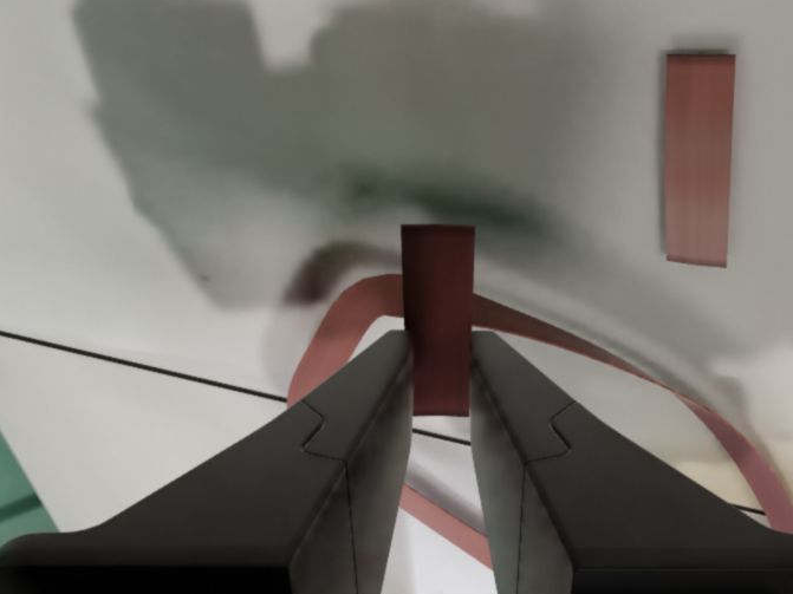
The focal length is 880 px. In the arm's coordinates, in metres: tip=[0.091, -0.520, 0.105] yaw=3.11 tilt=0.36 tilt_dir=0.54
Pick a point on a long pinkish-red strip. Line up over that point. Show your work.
Long pinkish-red strip: pixel (771, 495)
Where the gripper would land: (517, 182)
Error right in the image ≈ 0.069 m
Error up in the image ≈ -0.077 m
Image right, in the arm's axes = (cos(yaw), sin(yaw)) = (cos(3.11), sin(3.11)) = (-1.000, 0.032)
Image up, in the arm's axes = (-sin(yaw), cos(yaw)) = (-0.032, -1.000)
Move = error right * image right + error up * image up = 0.069 * (-1.000, 0.032) + (-0.077) * (-0.032, -1.000) = (-0.067, 0.079) m
Goal = tip + move = (0.091, -0.520) + (-0.067, 0.079) = (0.024, -0.441) m
Length of the move = sqrt((-0.067)^2 + 0.079^2) = 0.104 m
Lined up to begin with (within 0.02 m)? 0.104 >= 0.02, so no
